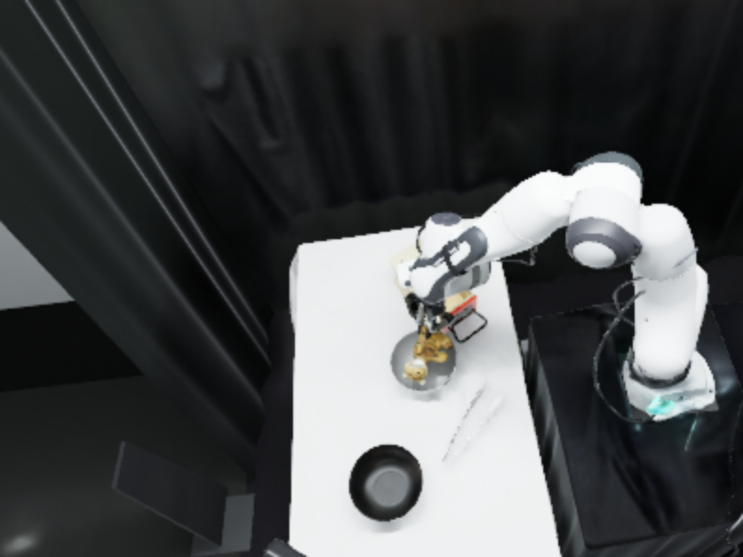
- For the black dish seen at [398, 488], is its width over 0.25 metres? Return JSON.
- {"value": false}
